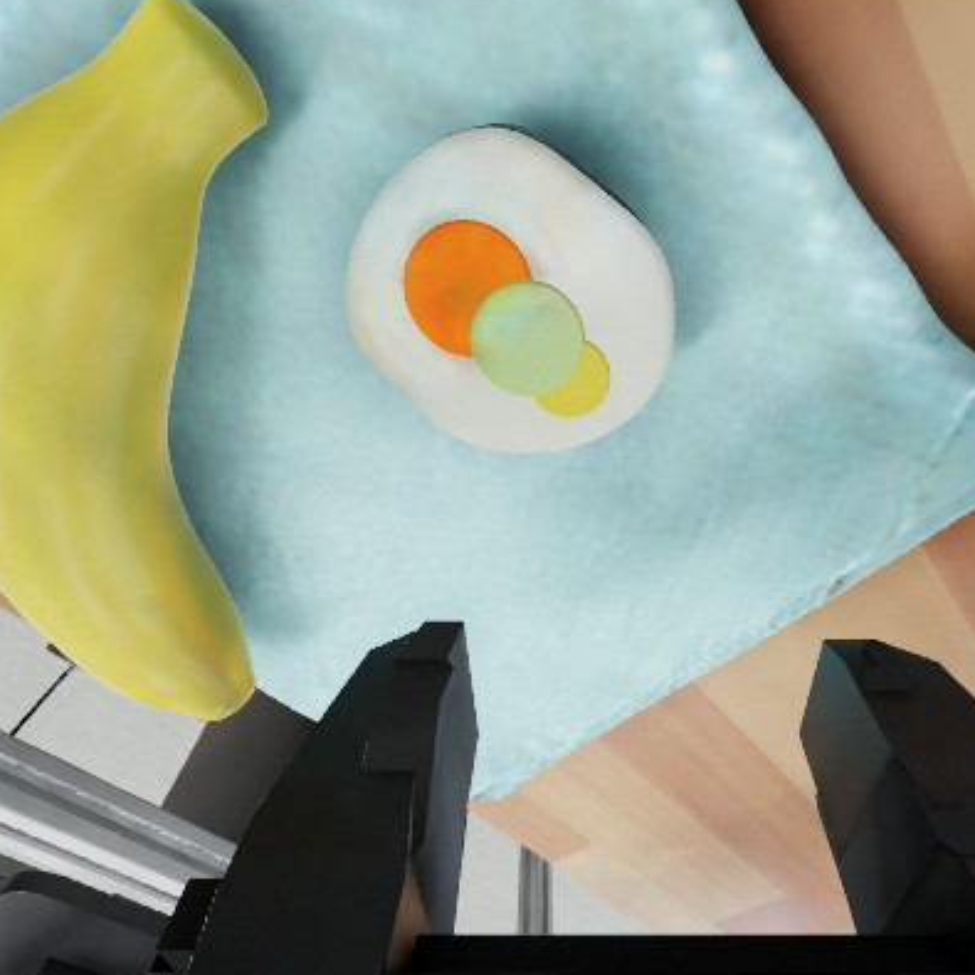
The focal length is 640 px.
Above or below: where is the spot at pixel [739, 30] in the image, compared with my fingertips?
above

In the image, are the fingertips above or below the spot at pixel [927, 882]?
above

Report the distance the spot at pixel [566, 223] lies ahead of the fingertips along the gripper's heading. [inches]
0.4 in

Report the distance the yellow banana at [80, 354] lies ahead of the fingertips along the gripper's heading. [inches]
0.3 in

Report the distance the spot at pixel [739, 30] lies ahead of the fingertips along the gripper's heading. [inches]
1.2 in

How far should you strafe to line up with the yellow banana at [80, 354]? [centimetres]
left by 6.7 cm

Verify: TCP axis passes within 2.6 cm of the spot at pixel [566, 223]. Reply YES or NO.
NO

